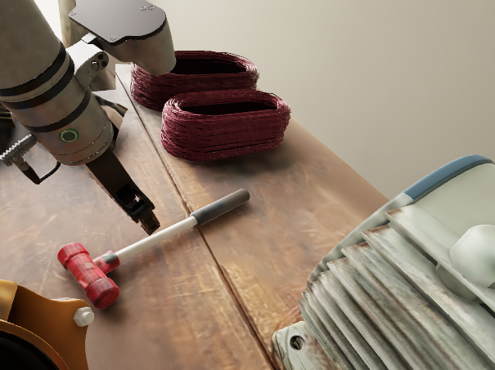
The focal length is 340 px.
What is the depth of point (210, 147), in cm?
61.5
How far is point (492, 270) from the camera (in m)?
0.21
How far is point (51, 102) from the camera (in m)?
0.23
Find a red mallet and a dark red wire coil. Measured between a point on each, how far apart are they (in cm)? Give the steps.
Red mallet: pixel (101, 289), depth ≈ 35.5 cm
Dark red wire coil: pixel (227, 121), depth ≈ 60.7 cm
Difference across the image ≈ 28.4 cm
Depth difference = 60.7 - 35.5 = 25.2 cm
Distance = sqrt(difference across the image^2 + depth difference^2) = sqrt(28.4^2 + 25.2^2) = 38.0 cm
